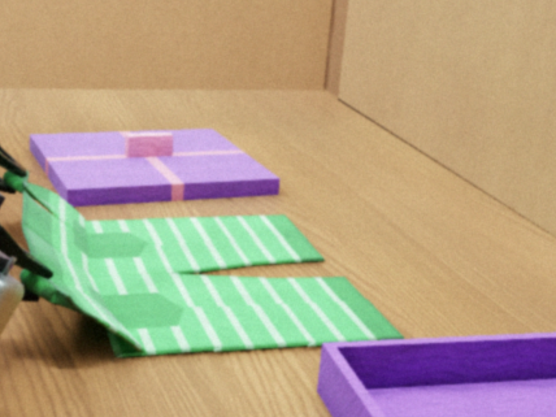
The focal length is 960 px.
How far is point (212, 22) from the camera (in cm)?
159.3
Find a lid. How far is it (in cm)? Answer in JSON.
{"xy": [147, 164], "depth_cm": 112.2}
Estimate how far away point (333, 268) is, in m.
0.909
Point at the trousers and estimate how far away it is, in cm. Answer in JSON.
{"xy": [139, 270], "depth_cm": 86.1}
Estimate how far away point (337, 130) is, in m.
1.419
